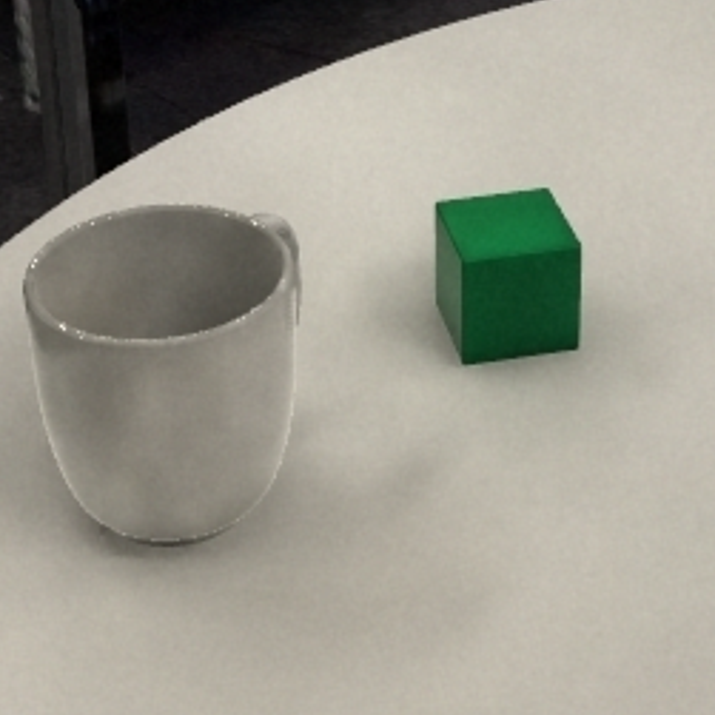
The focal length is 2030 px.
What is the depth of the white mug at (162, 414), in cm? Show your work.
Actual size ≈ 12.1 cm
Opposite edges: (162, 205), (162, 546)
Apparent size = 546 − 205 = 341 px
Distance from the camera = focal length × actual size ÷ apparent size = 2030 × 12.1 ÷ 341 = 72.0 cm
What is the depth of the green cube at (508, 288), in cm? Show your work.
Actual size ≈ 6.8 cm
Opposite edges: (508, 194), (508, 358)
Apparent size = 358 − 194 = 164 px
Distance from the camera = focal length × actual size ÷ apparent size = 2030 × 6.8 ÷ 164 = 84.2 cm
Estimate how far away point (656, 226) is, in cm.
91.4
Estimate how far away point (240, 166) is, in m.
0.964
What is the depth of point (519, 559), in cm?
70.8
